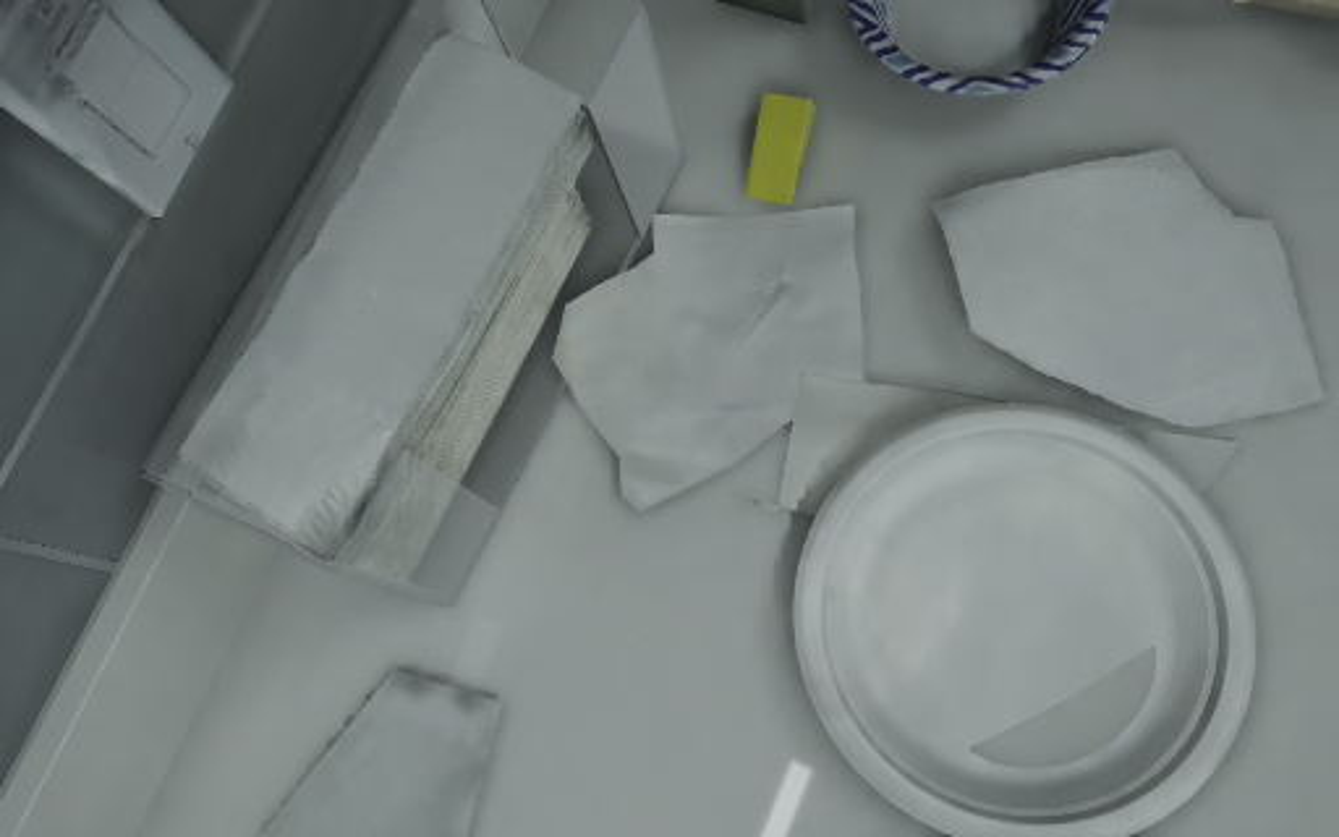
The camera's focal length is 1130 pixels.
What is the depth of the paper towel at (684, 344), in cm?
65.6
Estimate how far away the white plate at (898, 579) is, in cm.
55.6
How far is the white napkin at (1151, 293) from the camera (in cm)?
61.0
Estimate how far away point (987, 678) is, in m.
0.590
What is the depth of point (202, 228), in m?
0.530
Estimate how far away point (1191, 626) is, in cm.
57.6
